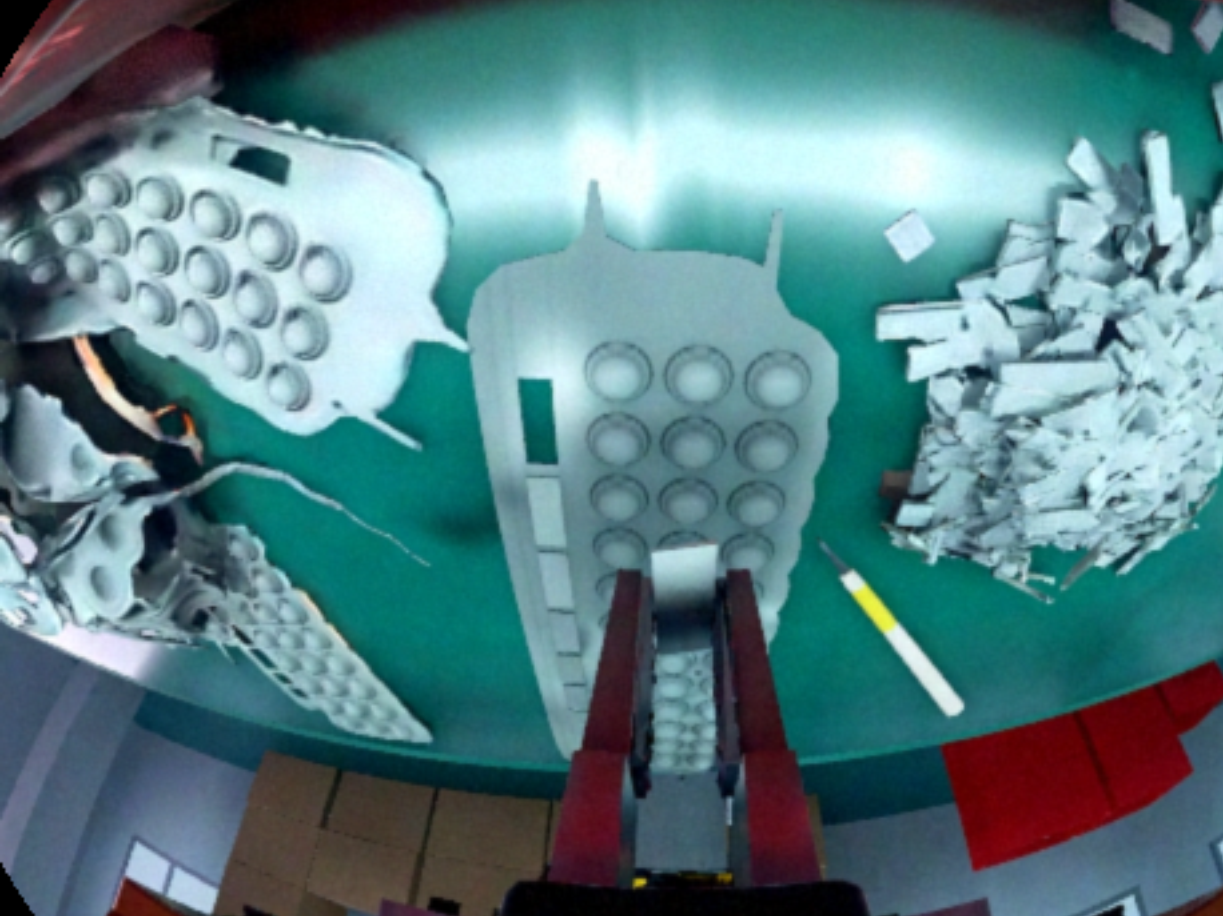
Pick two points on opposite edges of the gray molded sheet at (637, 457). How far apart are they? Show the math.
Physical size ≈ 11.4 cm
Opposite edges: (491, 487), (827, 420)
Size in pixels = √((827 − 491)² + (487 − 420)²) = 343 px
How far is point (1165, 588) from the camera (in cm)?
23.3
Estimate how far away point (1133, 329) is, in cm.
12.0
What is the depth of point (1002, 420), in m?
0.150
